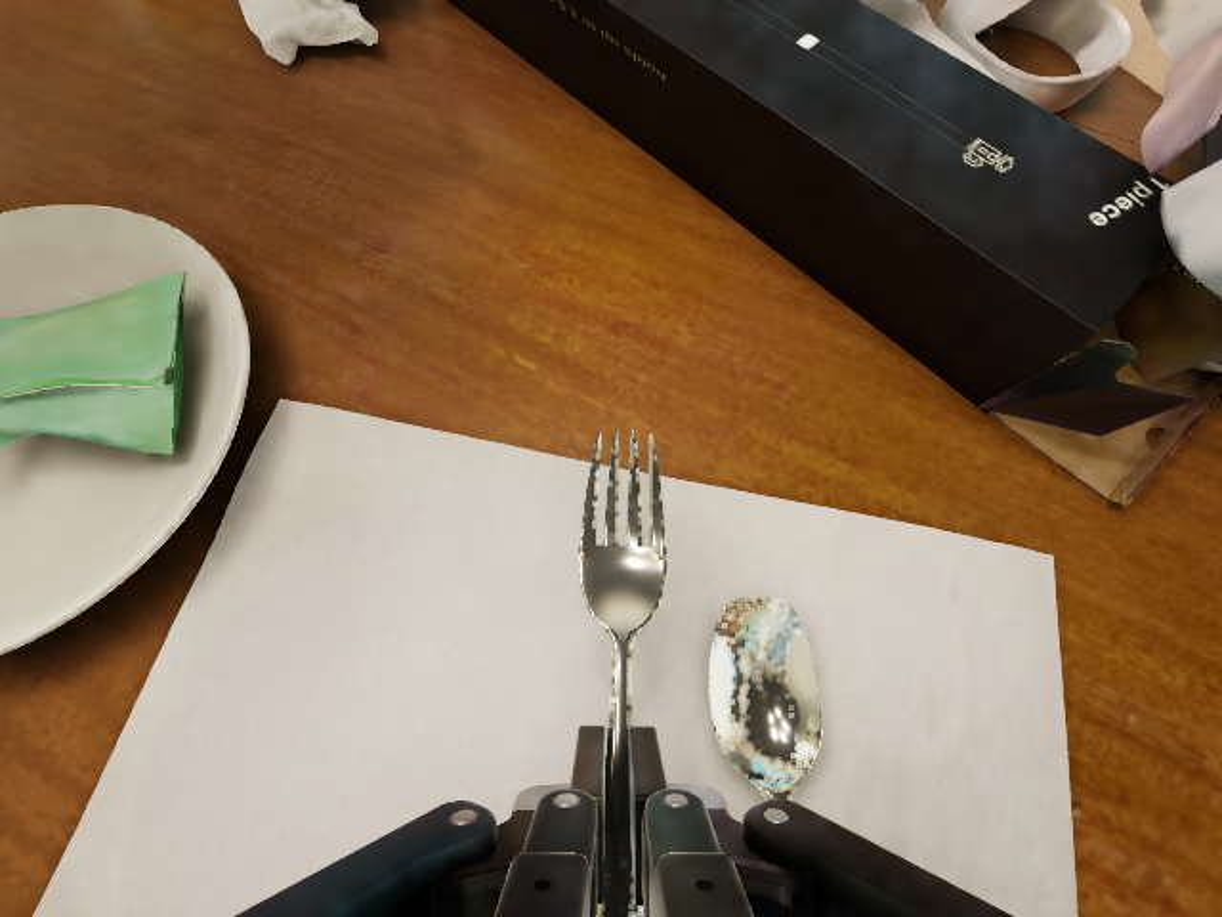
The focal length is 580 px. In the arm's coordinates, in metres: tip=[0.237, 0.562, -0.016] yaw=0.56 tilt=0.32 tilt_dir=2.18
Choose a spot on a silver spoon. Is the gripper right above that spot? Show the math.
Silver spoon: at (770, 728)
Spot straight below the gripper: (618, 741)
Error right in the image ≈ 0.057 m
Error up in the image ≈ 0.004 m
Image right, in the arm's axes = (cos(yaw), sin(yaw)) = (cos(0.56), sin(0.56)) = (0.847, 0.531)
Image up, in the arm's axes = (-sin(yaw), cos(yaw)) = (-0.531, 0.847)
Move = error right * image right + error up * image up = 0.057 * (0.847, 0.531) + 0.004 * (-0.531, 0.847) = (0.046, 0.034) m
Target = tip + move = (0.237, 0.562) + (0.046, 0.034) = (0.283, 0.596) m
Length of the move = sqrt(0.046^2 + 0.034^2) = 0.057 m
Lined up (within 0.02 m)? 0.057 >= 0.02, so no
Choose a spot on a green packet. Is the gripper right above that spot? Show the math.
Green packet: at (134, 396)
Spot straight below the gripper: (618, 741)
Error right in the image ≈ -0.208 m
Error up in the image ≈ 0.135 m
Image right, in the arm's axes = (cos(yaw), sin(yaw)) = (cos(0.56), sin(0.56)) = (0.847, 0.531)
Image up, in the arm's axes = (-sin(yaw), cos(yaw)) = (-0.531, 0.847)
Move = error right * image right + error up * image up = -0.208 * (0.847, 0.531) + 0.135 * (-0.531, 0.847) = (-0.248, 0.004) m
Target = tip + move = (0.237, 0.562) + (-0.248, 0.004) = (-0.011, 0.566) m
Length of the move = sqrt((-0.248)^2 + 0.004^2) = 0.248 m
Lined up (within 0.02 m)? 0.248 >= 0.02, so no
